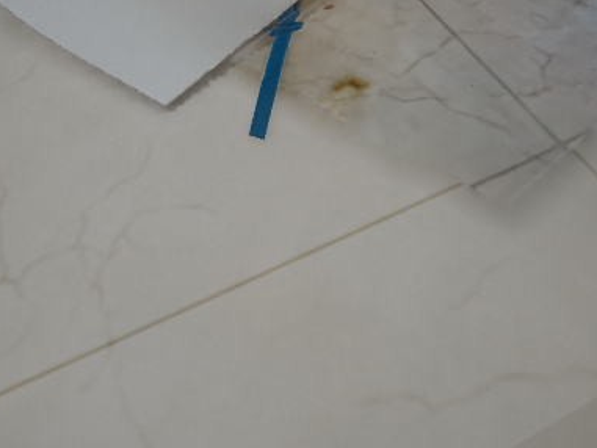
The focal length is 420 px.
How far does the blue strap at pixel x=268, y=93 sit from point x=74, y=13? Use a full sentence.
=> In the real scene, point x=74, y=13 and the blue strap at pixel x=268, y=93 are separated by 22.5 cm, point to point.
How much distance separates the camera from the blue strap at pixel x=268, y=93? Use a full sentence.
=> From the lens, the blue strap at pixel x=268, y=93 is about 40.7 cm away.
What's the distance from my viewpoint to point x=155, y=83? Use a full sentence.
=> Point x=155, y=83 is at a depth of 38.8 cm.
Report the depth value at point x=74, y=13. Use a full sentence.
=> The camera sees point x=74, y=13 at a depth of 39.4 cm.
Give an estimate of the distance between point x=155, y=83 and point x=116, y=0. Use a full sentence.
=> The segment joining point x=155, y=83 and point x=116, y=0 has a length of 11.5 cm.
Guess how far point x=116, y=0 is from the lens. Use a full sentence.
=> The distance between the lens and point x=116, y=0 is 40.3 cm.
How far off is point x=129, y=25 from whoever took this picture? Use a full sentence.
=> Seen from the camera, point x=129, y=25 lies at a depth of 39.8 cm.
